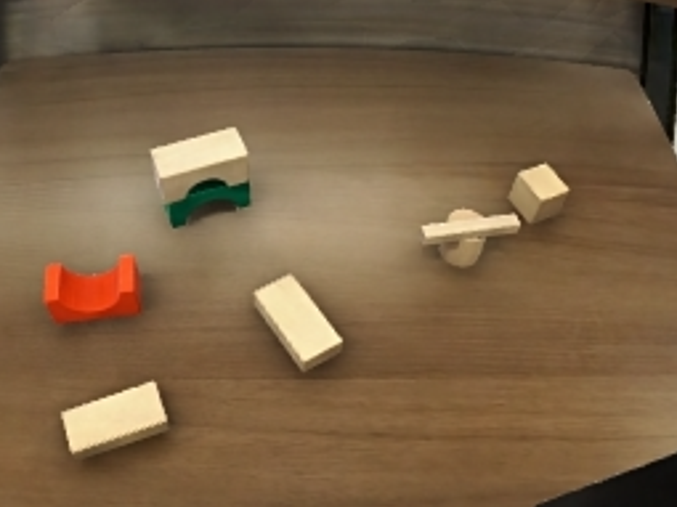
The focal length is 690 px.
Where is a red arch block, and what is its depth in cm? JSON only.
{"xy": [70, 293], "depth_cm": 43.9}
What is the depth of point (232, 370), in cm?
43.1
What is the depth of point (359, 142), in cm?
53.4
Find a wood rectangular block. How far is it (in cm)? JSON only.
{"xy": [134, 423], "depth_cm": 39.6}
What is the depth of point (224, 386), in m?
0.426
